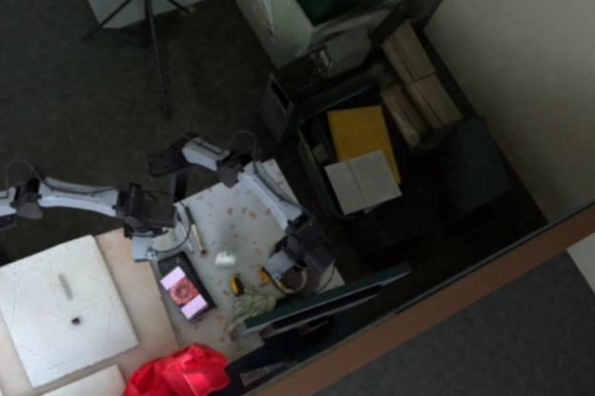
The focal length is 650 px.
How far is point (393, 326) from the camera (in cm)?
158.7
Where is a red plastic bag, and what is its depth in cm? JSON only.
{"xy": [168, 381], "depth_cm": 171.9}
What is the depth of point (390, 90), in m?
2.650
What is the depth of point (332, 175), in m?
2.530
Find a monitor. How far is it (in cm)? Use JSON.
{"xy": [275, 327], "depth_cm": 159.5}
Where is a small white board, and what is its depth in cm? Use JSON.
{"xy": [41, 289], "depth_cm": 179.2}
